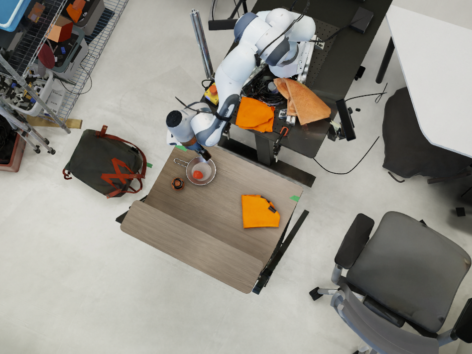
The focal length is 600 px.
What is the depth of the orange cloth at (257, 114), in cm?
270.8
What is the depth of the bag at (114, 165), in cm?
345.4
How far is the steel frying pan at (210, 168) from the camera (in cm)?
290.8
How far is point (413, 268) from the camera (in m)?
2.76
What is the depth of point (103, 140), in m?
3.37
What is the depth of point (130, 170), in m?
3.36
